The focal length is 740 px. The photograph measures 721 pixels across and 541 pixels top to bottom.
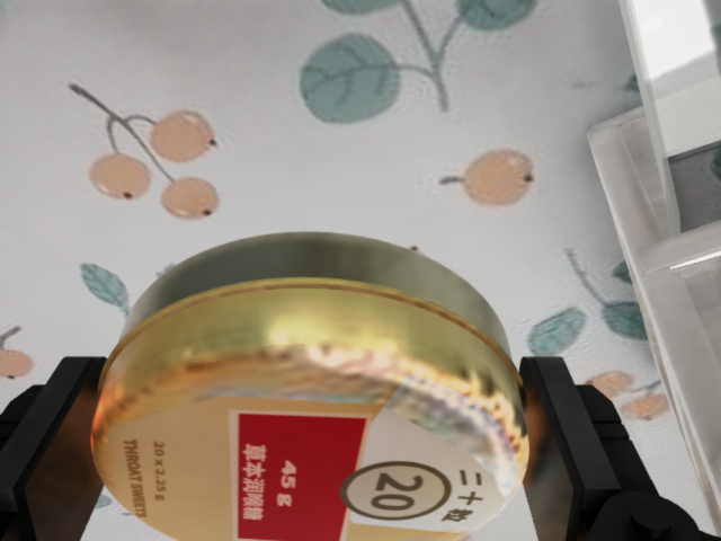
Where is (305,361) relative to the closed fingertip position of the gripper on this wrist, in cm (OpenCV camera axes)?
(0.1, -1.0, -3.9)

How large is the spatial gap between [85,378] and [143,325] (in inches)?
0.78

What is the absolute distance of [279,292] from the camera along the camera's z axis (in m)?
0.11

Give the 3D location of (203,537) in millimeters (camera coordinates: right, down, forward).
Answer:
(-30, 51, 142)

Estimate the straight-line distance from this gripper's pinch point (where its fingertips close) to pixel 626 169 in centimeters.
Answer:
12.9

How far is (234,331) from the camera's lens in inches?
4.11

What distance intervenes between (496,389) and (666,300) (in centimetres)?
9.2

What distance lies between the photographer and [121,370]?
0.375 feet

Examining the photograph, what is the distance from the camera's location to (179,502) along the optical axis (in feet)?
0.43

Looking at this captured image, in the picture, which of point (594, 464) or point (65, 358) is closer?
point (594, 464)

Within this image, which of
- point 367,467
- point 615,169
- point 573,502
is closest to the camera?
point 573,502

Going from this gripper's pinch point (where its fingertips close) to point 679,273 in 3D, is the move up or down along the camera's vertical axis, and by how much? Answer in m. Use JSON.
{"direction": "up", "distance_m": 0.022}

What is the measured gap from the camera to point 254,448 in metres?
0.12

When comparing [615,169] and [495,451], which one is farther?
[615,169]

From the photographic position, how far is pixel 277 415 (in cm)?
11.3

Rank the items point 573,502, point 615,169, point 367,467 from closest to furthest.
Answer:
1. point 573,502
2. point 367,467
3. point 615,169

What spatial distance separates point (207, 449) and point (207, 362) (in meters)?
0.02

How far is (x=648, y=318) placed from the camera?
0.935 ft

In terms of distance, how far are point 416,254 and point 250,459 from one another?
43mm

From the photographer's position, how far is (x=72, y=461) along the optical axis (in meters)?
0.12

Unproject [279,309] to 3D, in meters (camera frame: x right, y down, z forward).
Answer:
(-0.012, 0.006, 0.106)

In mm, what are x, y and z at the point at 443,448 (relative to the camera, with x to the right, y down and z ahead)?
(13, 29, 119)

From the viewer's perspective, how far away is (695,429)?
0.536 ft

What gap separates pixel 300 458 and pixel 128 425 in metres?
0.03

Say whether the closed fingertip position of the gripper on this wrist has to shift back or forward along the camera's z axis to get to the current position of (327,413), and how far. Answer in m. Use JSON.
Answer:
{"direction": "back", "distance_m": 0.030}

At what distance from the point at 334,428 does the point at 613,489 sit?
0.04m

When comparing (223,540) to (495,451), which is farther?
(223,540)
